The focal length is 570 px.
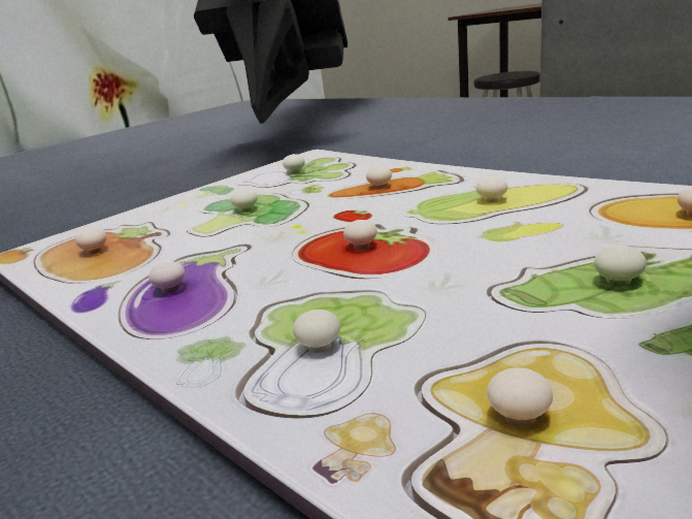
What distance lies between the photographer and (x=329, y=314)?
163 millimetres

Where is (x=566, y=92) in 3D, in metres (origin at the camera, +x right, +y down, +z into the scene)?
(0.225, -0.171, 0.592)

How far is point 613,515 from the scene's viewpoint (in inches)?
3.89

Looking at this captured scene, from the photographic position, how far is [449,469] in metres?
0.114

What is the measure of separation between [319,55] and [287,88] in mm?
40

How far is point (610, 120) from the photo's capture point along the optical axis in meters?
0.423

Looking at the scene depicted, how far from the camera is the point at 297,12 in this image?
427mm

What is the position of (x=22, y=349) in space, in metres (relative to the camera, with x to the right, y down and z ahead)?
(-0.118, 0.033, 0.202)

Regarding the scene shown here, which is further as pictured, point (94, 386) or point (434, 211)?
point (434, 211)

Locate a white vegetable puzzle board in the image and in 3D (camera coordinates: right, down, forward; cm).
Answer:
[652, 355], at (7.5, 2.3, 14.0)

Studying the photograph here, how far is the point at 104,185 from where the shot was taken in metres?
0.431

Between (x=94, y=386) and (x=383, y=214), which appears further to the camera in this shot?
(x=383, y=214)

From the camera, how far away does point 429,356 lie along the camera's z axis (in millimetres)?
153

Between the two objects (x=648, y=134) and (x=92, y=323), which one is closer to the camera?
(x=92, y=323)

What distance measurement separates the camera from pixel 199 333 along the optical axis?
0.182m

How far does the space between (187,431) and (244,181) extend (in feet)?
0.736

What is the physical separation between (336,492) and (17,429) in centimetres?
10.3

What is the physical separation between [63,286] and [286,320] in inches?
4.31
